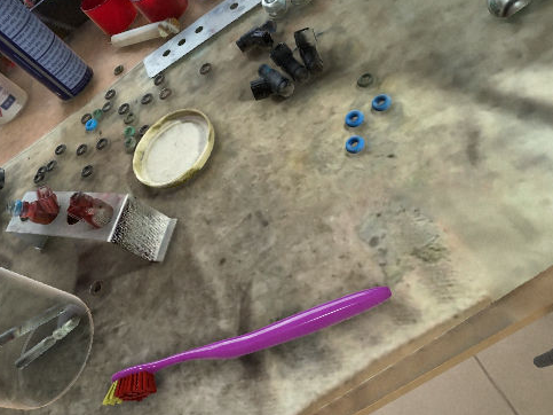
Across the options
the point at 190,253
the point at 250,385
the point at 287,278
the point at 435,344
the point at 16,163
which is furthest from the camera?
the point at 16,163

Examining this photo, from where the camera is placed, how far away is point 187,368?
0.29 m

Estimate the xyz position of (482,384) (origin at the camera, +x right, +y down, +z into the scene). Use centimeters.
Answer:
(47.5, 40.8, 101.5)

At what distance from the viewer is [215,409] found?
0.883 feet

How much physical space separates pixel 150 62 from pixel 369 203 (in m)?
0.32

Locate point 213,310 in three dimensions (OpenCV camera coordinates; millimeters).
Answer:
(-43, 71, 302)

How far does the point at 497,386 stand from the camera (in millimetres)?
1001

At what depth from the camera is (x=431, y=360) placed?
234mm

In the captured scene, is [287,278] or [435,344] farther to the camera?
[287,278]

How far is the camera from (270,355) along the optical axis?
0.887ft

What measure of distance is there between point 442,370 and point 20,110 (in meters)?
0.57

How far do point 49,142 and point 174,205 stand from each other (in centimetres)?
22.8

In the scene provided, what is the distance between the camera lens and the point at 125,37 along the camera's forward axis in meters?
0.51

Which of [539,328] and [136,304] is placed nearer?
[136,304]

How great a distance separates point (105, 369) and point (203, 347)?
9.1cm

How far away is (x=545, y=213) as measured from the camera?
0.24 m

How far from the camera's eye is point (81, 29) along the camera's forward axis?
0.60 m
